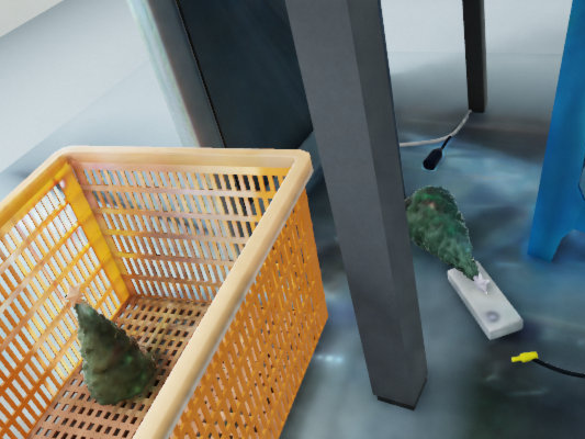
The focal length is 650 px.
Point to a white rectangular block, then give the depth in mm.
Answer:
[487,314], 899 mm

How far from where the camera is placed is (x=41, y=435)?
0.902 meters

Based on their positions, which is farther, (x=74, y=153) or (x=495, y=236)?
(x=495, y=236)

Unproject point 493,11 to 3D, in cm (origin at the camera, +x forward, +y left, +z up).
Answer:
(173.7, -53.7, 55.6)

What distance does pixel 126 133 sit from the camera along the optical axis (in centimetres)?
163.5

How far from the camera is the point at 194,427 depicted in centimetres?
86.1

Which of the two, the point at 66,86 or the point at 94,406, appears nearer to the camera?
the point at 94,406

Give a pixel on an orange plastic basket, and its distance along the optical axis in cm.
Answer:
[194, 385], 57.9 cm

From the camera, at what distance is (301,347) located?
2.869 feet

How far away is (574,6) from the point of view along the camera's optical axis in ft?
2.509

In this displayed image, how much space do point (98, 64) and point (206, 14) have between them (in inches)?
48.62

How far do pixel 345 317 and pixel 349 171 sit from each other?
0.413 m

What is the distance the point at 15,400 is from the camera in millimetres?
993

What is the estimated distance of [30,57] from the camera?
226.8 centimetres

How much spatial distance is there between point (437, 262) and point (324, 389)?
0.287 metres

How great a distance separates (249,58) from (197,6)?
153 mm

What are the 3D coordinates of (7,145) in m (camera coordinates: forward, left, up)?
(1.733, 0.764, 0.198)

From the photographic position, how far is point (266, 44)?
3.606 ft

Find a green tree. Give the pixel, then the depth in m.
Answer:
[109,383], 0.904 m

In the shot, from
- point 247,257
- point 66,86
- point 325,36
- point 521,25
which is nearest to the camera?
point 325,36
